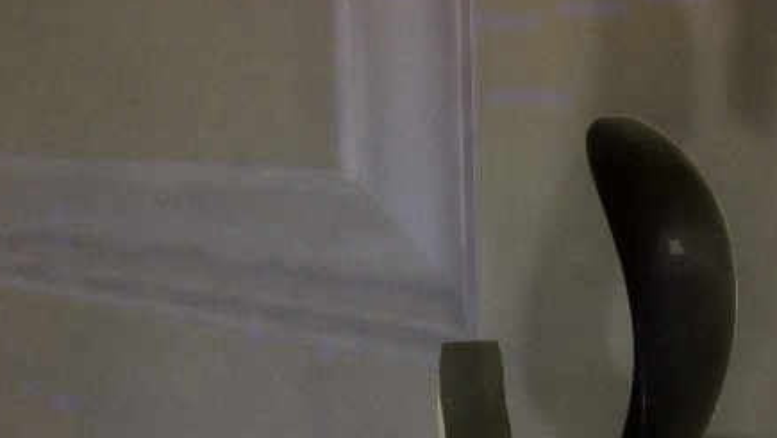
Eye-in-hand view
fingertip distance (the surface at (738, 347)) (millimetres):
77
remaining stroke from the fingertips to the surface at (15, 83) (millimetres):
270
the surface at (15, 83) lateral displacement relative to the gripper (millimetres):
left: 170
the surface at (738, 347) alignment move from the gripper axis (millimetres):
right: 29 / down: 18
